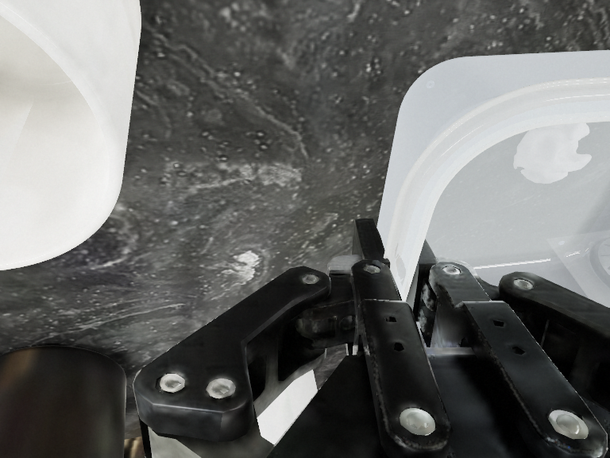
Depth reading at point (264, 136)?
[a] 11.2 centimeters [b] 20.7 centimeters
b
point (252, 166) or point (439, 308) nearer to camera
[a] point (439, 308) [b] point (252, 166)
a
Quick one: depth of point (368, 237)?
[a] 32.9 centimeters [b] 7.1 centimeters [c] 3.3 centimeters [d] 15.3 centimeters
d
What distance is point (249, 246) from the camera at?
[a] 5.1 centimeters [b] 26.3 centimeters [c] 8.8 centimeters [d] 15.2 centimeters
b
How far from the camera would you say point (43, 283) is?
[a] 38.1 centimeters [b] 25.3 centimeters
b
